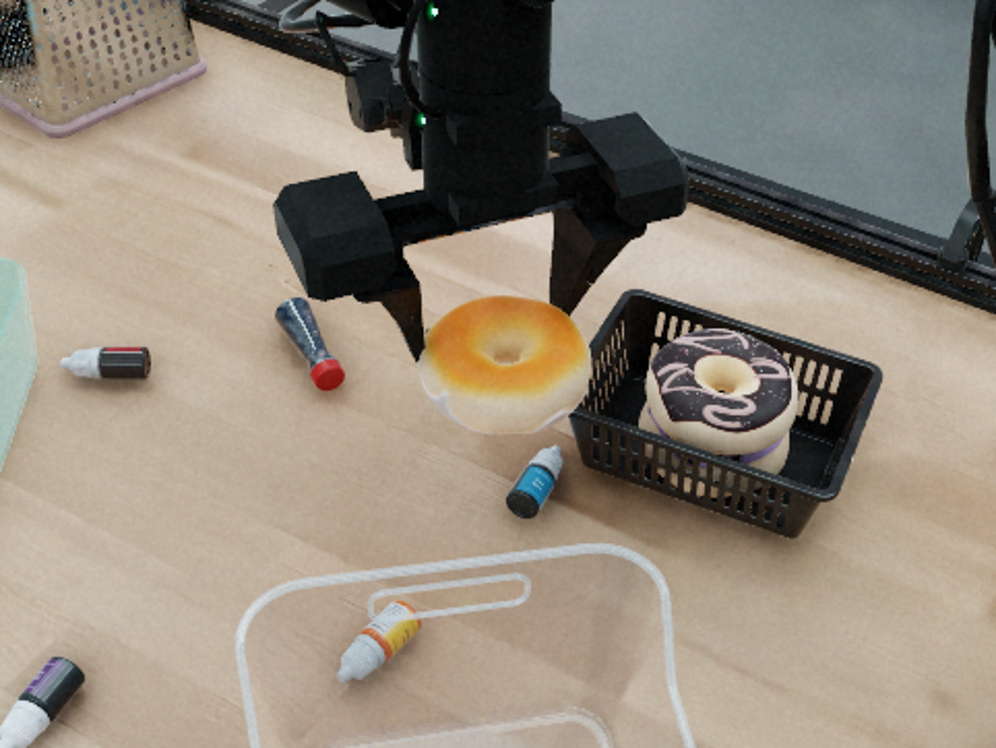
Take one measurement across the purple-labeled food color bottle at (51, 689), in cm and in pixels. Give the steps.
Real span ≈ 2.4 cm
Edge pixels: (38, 706), (72, 663)
Span in the image = √((72 - 38)² + (706 - 663)²) = 55 px
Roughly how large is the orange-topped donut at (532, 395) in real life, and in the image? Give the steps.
Real span ≈ 8.4 cm
Edge pixels: (417, 364), (590, 364)
Span in the image = 590 - 417 = 173 px
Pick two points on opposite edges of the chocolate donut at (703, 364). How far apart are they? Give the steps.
Real span ≈ 7.9 cm
Edge pixels: (646, 391), (797, 391)
Span in the image = 797 - 646 = 151 px
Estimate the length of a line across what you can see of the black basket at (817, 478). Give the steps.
Real span ≈ 11.0 cm
Edge pixels: (686, 502), (750, 323)
Span in the image = √((750 - 686)² + (502 - 323)²) = 190 px
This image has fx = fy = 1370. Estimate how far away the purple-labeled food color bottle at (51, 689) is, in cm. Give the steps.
Depth = focal length · real span / span in the image = 1370 · 2.4 / 55 = 59.8 cm
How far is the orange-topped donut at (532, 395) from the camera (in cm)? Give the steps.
Depth = focal length · real span / span in the image = 1370 · 8.4 / 173 = 66.5 cm
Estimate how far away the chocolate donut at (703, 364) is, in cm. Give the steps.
Depth = focal length · real span / span in the image = 1370 · 7.9 / 151 = 71.7 cm
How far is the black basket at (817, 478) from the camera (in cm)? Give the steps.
Depth = focal length · real span / span in the image = 1370 · 11.0 / 190 = 79.3 cm
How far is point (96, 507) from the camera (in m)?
0.709
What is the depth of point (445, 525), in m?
0.717
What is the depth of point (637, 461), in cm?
76.0
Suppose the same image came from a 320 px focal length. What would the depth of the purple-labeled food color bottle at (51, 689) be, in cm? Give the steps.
Depth = focal length · real span / span in the image = 320 · 2.4 / 55 = 14.0 cm
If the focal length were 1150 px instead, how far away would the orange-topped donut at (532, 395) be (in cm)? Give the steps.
Depth = focal length · real span / span in the image = 1150 · 8.4 / 173 = 55.8 cm
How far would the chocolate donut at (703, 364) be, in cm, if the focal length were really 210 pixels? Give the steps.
Depth = focal length · real span / span in the image = 210 · 7.9 / 151 = 11.0 cm
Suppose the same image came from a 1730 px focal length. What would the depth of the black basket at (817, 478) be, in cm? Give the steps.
Depth = focal length · real span / span in the image = 1730 · 11.0 / 190 = 100.2 cm
